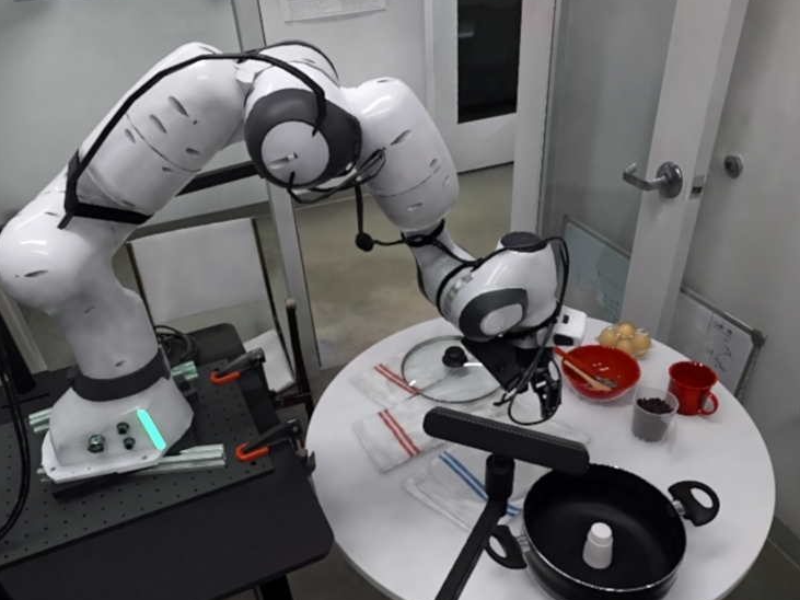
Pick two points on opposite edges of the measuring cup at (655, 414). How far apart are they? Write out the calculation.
Real size ≈ 10.9 cm
Edges: (652, 443), (658, 387)
Size in pixels = √((658 − 652)² + (443 − 387)²) = 56 px
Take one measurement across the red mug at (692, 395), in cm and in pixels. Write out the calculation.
Real size ≈ 11.3 cm
Edges: (692, 361), (692, 415)
Size in pixels = 415 − 361 = 54 px
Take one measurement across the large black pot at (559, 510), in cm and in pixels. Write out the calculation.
Real size ≈ 25.1 cm
Edges: (534, 483), (678, 572)
Size in pixels = √((678 − 534)² + (572 − 483)²) = 169 px
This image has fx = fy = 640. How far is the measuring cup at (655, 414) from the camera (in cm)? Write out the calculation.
Depth = focal length × real size ÷ size in pixels = 640 × 10.9 ÷ 56 = 124.6 cm
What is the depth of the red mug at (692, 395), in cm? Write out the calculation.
Depth = focal length × real size ÷ size in pixels = 640 × 11.3 ÷ 54 = 133.9 cm
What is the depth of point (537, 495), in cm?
108.6
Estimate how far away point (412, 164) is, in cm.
73.1
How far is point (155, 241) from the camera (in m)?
2.122
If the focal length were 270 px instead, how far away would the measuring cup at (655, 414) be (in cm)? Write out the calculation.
Depth = focal length × real size ÷ size in pixels = 270 × 10.9 ÷ 56 = 52.6 cm
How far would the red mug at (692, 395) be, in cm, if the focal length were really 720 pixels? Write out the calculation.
Depth = focal length × real size ÷ size in pixels = 720 × 11.3 ÷ 54 = 150.7 cm
